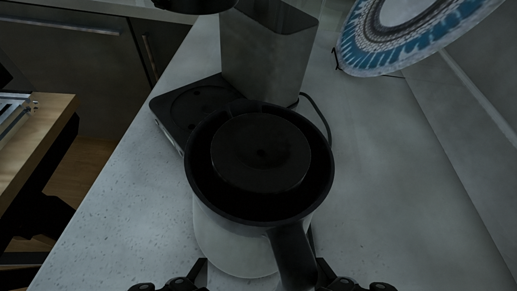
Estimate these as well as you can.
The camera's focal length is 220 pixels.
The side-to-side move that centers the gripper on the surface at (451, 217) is 31.7 centimeters right.
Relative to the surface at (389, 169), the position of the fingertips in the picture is lower.
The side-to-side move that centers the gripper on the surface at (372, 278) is 15.2 centimeters right.
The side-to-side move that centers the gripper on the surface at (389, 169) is 24.4 centimeters right.
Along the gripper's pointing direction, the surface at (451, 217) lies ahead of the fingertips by 17.7 centimeters.
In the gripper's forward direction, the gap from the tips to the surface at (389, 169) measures 22.0 centimeters.
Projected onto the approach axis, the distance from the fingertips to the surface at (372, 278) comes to 11.7 centimeters.
